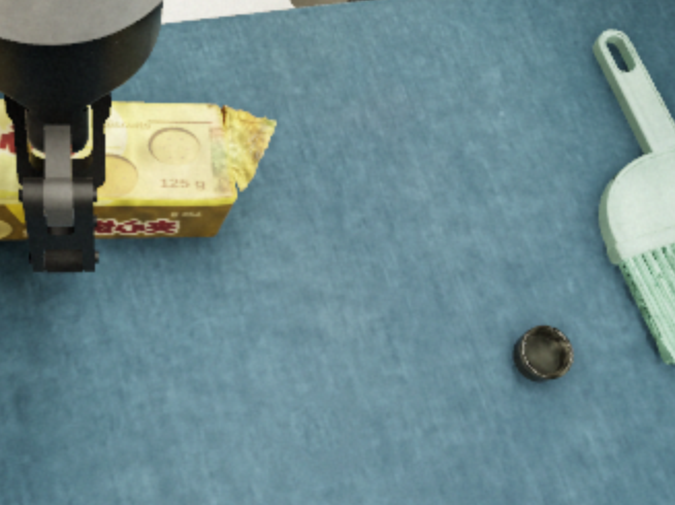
the black cap at (550, 349), width
Give it in centimeters. A rough figure will do. Just the number.
Answer:
3
